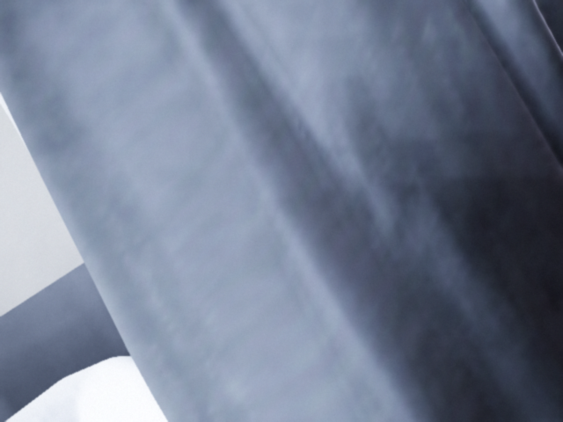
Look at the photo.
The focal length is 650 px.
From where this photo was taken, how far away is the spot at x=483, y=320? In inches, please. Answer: 2.9
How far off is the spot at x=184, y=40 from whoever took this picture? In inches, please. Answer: 3.3
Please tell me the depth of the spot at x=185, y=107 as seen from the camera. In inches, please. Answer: 3.3
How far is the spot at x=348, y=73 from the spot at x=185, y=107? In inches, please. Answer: 0.8
